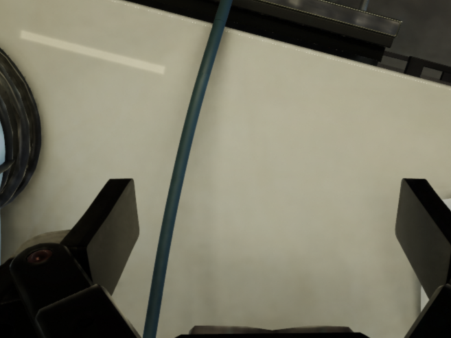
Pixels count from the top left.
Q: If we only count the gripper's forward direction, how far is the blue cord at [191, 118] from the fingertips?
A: 0.138m
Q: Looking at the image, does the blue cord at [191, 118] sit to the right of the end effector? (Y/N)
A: N
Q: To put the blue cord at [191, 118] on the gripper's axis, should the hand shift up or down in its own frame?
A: down
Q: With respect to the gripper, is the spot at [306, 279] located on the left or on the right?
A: right
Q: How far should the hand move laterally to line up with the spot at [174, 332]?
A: 0.078m left
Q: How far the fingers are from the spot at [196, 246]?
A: 0.226m
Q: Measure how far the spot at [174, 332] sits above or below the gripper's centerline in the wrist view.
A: 0.230m down
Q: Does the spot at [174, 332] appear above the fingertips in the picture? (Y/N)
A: N
